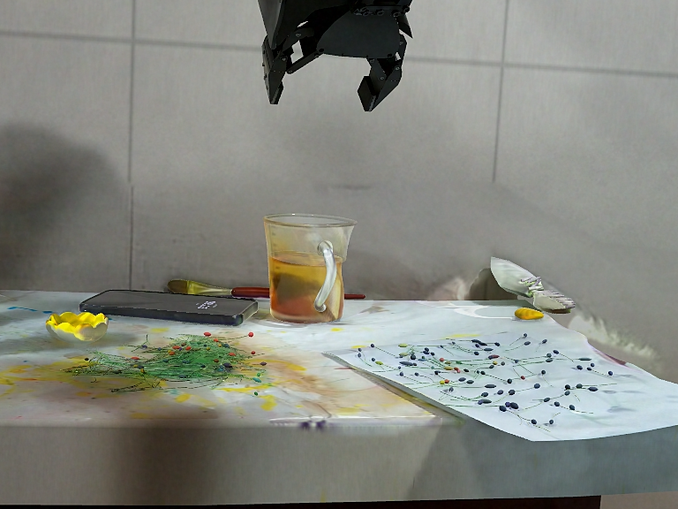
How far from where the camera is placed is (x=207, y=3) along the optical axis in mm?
1136

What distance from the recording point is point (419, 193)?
3.914 feet

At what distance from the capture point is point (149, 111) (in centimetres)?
114.6

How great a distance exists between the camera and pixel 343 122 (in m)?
1.171

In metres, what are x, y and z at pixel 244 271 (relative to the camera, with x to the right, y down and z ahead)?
(-0.104, 0.019, 1.183)

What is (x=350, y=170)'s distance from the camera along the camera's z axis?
1180 millimetres

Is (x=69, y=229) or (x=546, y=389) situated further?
(x=69, y=229)

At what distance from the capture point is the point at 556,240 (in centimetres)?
122.0

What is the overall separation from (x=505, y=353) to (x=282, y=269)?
0.238 meters

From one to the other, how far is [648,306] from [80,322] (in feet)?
2.133

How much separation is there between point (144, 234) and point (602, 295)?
0.522m

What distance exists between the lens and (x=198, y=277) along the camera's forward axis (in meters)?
1.179

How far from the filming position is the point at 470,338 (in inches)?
39.78

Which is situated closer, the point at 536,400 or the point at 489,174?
the point at 536,400

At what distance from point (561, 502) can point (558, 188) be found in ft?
1.542

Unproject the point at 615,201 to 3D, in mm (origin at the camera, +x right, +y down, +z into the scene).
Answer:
(314, -61, 1221)
